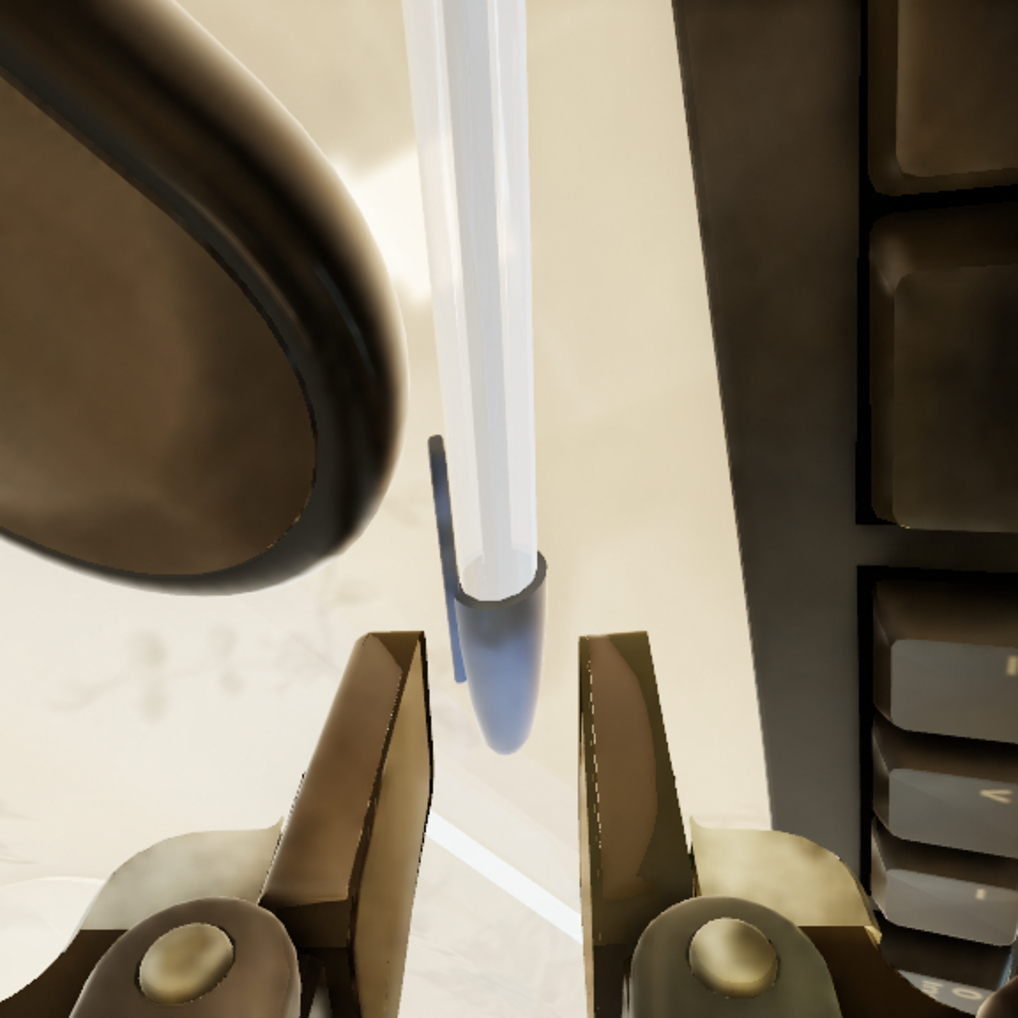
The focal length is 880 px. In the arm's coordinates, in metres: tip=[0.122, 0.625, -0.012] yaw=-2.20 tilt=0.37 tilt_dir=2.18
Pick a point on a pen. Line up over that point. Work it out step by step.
Pen: pixel (502, 554)
Going straight down, the gripper lands at: (523, 618)
Offset right in the picture ≈ -0.003 m
Offset up in the picture ≈ 0.010 m
Picture right, in the arm's axes = (cos(yaw), sin(yaw)) = (cos(-2.20), sin(-2.20)) = (-0.589, -0.808)
Picture up, in the arm's axes = (-sin(yaw), cos(yaw)) = (0.808, -0.589)
Move = offset right × picture right + offset up × picture up = -0.003 × (-0.589, -0.808) + 0.010 × (0.808, -0.589) = (0.010, -0.003) m
New position = tip + move = (0.122, 0.625) + (0.010, -0.003) = (0.132, 0.622) m
Distance to move = √(0.010² + (-0.003)²) = 0.010 m
Lined up before moving (within 0.02 m)? 0.010 < 0.02, so yes
